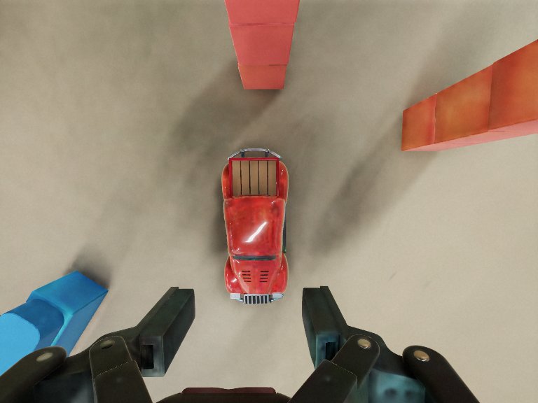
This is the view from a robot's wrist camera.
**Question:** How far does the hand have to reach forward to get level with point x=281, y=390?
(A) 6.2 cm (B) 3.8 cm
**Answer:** B

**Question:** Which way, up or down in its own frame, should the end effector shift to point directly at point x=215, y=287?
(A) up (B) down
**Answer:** B

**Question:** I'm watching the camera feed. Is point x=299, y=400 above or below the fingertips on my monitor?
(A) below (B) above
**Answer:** A

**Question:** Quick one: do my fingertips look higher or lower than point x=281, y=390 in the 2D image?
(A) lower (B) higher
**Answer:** B

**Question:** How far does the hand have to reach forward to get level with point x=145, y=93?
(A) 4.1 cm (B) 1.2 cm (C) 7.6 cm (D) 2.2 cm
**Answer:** A

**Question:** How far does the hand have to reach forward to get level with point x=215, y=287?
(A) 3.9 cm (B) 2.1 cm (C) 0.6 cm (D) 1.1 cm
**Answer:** A

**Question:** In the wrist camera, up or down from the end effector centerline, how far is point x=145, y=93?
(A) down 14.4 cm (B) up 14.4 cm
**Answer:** B

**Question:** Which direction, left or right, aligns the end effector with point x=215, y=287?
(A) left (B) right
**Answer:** A

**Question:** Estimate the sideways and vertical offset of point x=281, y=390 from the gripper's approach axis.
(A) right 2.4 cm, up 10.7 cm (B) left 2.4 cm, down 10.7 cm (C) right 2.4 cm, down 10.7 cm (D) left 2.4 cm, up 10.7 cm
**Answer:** C

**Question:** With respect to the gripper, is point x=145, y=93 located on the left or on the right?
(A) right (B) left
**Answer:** B

